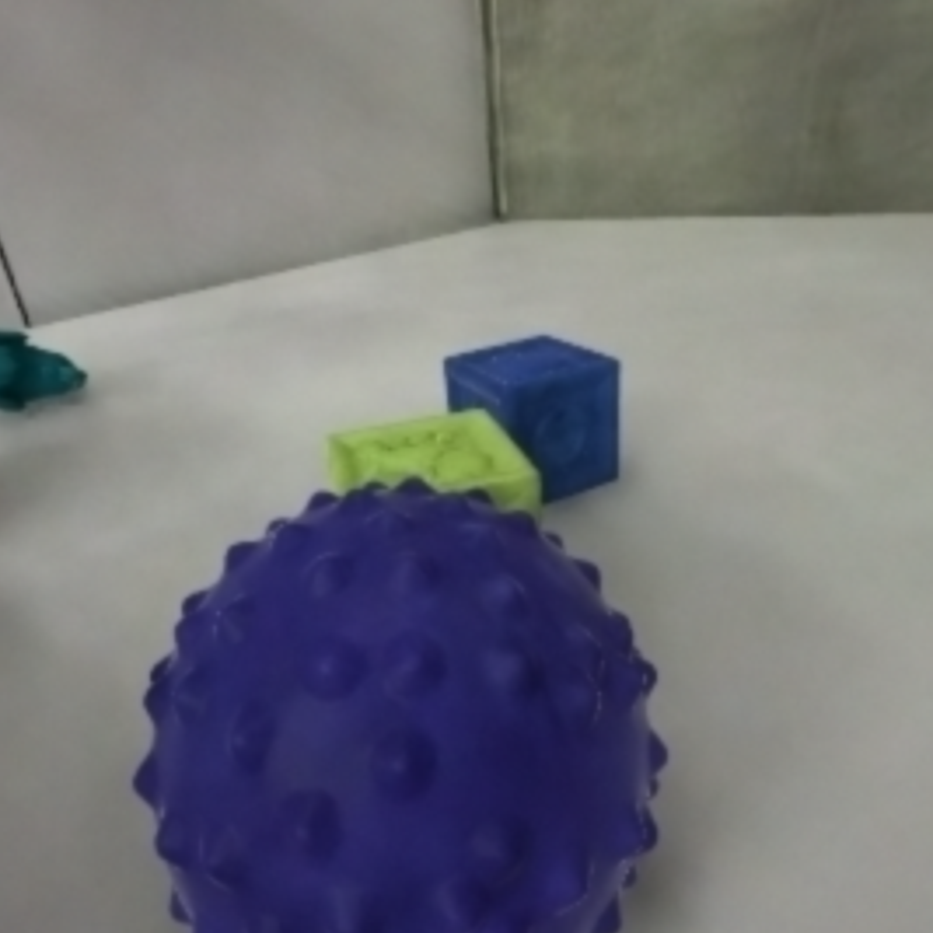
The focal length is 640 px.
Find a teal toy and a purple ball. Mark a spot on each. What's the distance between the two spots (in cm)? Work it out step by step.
Teal toy: pixel (19, 368), depth ≈ 43.1 cm
Purple ball: pixel (382, 707), depth ≈ 7.6 cm
Difference in the image plane ≈ 29.2 cm
Depth difference = 43.1 − 7.6 = 35.5 cm
Distance = √(difference in the image plane² + depth difference²) = √(29.2² + 35.5²) = 46.0 cm
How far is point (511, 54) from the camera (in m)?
1.194
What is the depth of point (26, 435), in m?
0.400
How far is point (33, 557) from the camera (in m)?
0.262
